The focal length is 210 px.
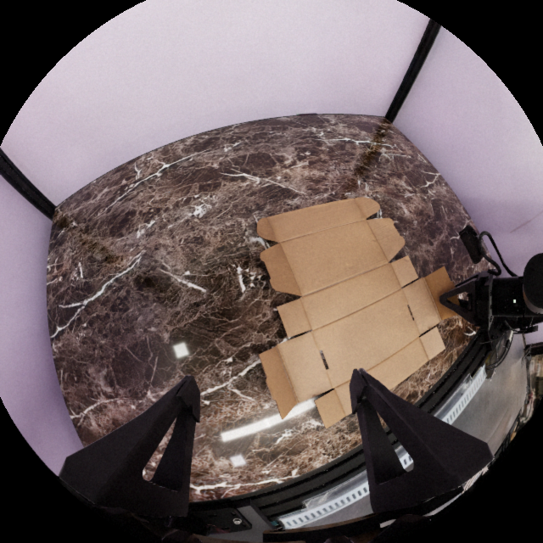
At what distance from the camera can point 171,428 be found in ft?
0.696

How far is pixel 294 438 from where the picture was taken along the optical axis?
222mm

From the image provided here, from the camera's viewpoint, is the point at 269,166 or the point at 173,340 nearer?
the point at 173,340

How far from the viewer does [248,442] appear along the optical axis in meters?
0.216

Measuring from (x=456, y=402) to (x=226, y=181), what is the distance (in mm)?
638

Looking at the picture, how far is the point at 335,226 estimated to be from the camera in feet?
1.094

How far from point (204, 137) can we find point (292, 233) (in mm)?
332

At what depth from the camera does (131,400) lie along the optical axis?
8.57 inches

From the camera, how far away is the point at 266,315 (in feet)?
0.917

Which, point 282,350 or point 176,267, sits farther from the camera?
point 176,267

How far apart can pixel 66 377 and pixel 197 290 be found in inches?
12.90

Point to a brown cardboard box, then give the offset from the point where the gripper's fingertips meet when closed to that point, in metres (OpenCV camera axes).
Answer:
(335,270), offset (0.097, -0.058, 0.213)

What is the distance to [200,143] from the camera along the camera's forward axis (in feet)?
1.275

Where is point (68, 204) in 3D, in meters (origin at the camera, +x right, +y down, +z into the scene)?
(-0.515, -0.169, 0.320)

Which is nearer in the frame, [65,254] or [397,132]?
[65,254]

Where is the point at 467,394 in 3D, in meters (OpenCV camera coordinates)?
(0.419, 0.262, 0.237)

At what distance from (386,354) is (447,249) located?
0.299 m

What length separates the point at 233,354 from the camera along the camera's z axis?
25.9 cm
